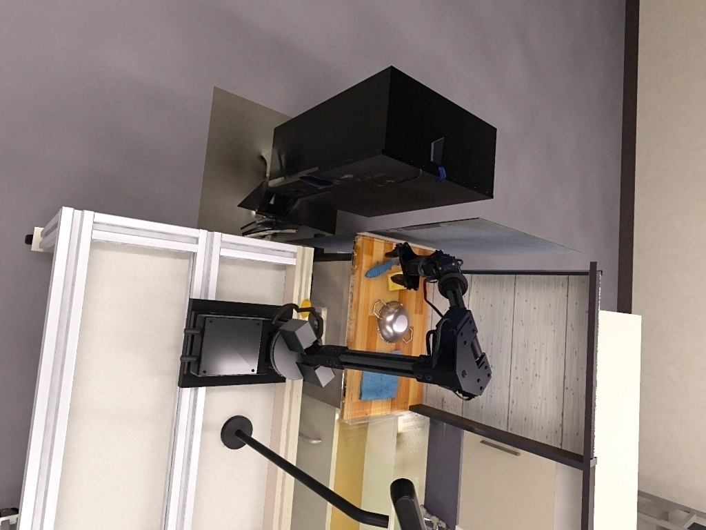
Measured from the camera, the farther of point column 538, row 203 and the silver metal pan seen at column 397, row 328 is point column 538, row 203.
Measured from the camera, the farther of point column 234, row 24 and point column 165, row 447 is point column 234, row 24.
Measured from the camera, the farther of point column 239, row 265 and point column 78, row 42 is point column 78, row 42.
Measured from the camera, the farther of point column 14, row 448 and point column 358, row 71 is point column 358, row 71.
